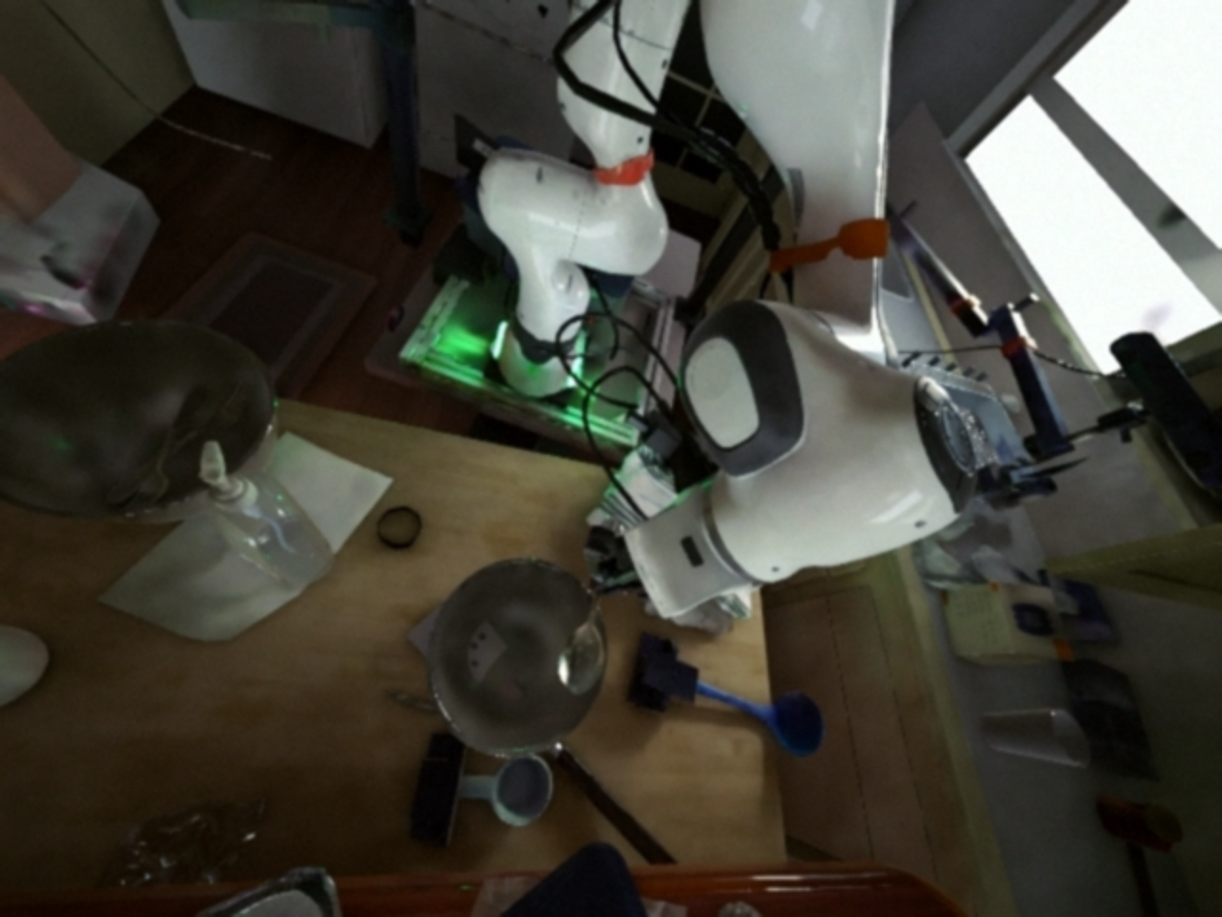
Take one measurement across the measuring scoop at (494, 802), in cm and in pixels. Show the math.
Actual size ≈ 15.0 cm
Endpoints: (418, 783), (540, 814)
Size in pixels = sqrt((540 - 418)^2 + (814 - 783)^2) = 126 px
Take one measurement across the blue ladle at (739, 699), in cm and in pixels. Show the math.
Actual size ≈ 31.3 cm
Endpoints: (634, 667), (824, 725)
Size in pixels = sqrt((824 - 634)^2 + (725 - 667)^2) = 199 px
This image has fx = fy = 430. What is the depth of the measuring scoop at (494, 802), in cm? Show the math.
Depth = focal length * actual size / size in pixels = 430 * 15.0 / 126 = 51.2 cm
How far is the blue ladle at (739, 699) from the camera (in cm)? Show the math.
Depth = focal length * actual size / size in pixels = 430 * 31.3 / 199 = 67.6 cm
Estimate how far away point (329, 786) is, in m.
0.490
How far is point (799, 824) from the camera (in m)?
1.098
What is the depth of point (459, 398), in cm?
84.2
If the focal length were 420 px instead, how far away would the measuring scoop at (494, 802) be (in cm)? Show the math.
Depth = focal length * actual size / size in pixels = 420 * 15.0 / 126 = 50.0 cm
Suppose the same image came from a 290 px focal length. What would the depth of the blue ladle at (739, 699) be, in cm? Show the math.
Depth = focal length * actual size / size in pixels = 290 * 31.3 / 199 = 45.6 cm
